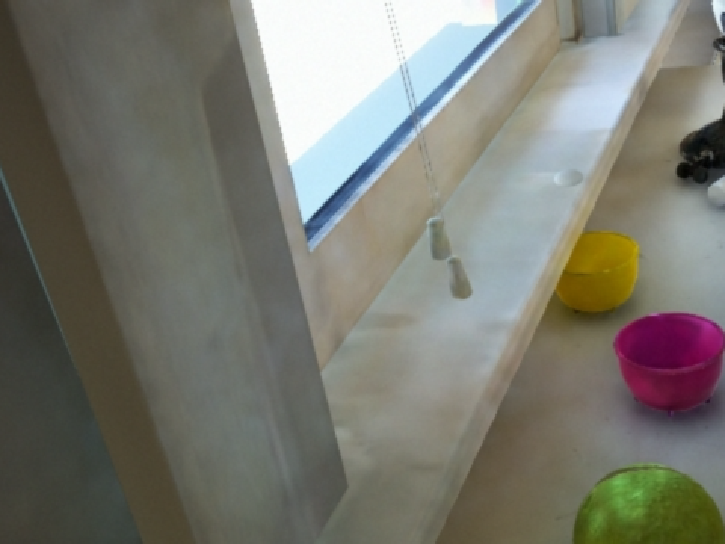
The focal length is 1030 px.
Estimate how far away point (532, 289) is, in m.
0.558
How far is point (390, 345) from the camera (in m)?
0.529
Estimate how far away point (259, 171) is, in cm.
35.9
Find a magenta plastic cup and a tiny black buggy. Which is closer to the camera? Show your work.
Magenta plastic cup: pixel (681, 380), depth ≈ 53.8 cm
Tiny black buggy: pixel (703, 159), depth ≈ 81.6 cm
Comparison: 53.8 < 81.6
Answer: magenta plastic cup
